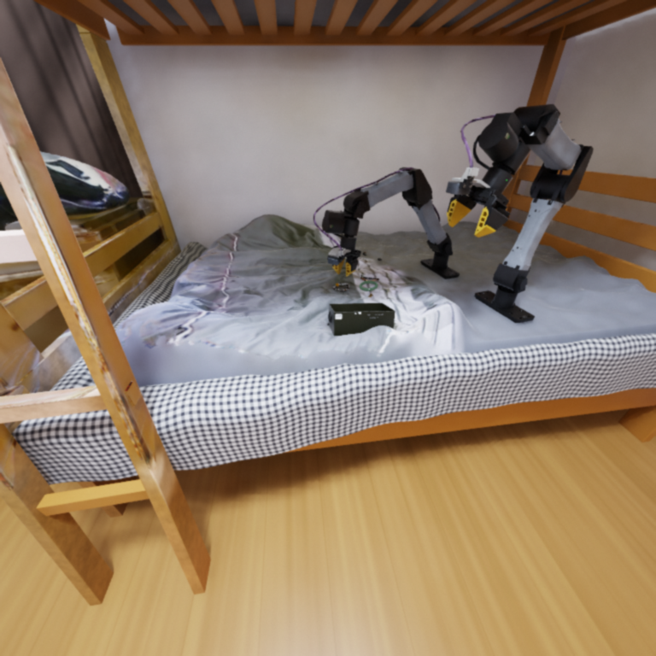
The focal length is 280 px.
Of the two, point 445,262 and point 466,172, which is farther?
point 445,262

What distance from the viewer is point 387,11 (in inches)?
40.86

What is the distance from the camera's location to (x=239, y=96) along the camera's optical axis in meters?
1.371

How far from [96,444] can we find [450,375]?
0.856m

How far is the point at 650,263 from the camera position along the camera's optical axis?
119.2 cm

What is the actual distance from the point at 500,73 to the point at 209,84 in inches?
58.00

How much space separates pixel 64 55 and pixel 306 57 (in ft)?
3.432

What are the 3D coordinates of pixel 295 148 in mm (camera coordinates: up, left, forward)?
(976, 179, 1517)

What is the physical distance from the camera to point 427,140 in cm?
157.3

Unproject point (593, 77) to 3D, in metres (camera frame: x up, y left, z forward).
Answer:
(1.208, -1.278, 1.346)

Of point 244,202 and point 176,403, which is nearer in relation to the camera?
point 176,403

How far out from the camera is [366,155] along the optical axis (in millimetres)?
1578

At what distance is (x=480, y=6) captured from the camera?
3.469 ft

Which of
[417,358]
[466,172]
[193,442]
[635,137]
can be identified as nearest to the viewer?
[466,172]

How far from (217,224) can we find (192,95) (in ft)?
1.968

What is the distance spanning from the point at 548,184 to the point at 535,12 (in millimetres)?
999

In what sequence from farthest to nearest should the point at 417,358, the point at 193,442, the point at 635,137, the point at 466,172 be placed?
the point at 635,137 > the point at 417,358 > the point at 193,442 > the point at 466,172

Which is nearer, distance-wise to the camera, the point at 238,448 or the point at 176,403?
the point at 176,403

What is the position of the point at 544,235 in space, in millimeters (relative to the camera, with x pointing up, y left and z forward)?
(494, -1154, 1489)

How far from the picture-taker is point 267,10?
1003 millimetres

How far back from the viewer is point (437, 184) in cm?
171.1

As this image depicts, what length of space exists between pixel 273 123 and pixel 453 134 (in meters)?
0.999

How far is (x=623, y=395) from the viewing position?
98.1 centimetres
